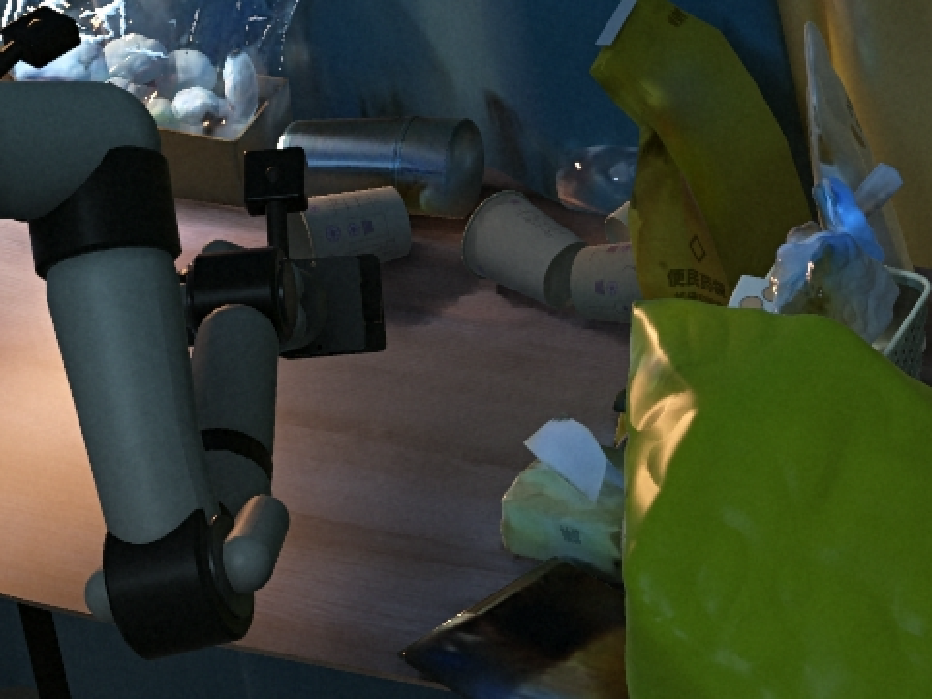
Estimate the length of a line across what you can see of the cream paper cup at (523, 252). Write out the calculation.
Real size ~ 6.3 cm
Edges: (510, 288), (540, 211)
Apparent size = sqrt((540 - 510)**2 + (288 - 211)**2) = 83 px
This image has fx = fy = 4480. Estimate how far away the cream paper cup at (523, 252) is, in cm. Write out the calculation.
Distance = focal length * real size / apparent size = 4480 * 6.3 / 83 = 340.0 cm
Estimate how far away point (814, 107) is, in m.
3.128
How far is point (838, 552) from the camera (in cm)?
280.4
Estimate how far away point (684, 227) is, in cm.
321.9
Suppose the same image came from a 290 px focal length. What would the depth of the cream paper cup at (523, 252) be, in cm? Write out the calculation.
Distance = focal length * real size / apparent size = 290 * 6.3 / 83 = 22.0 cm
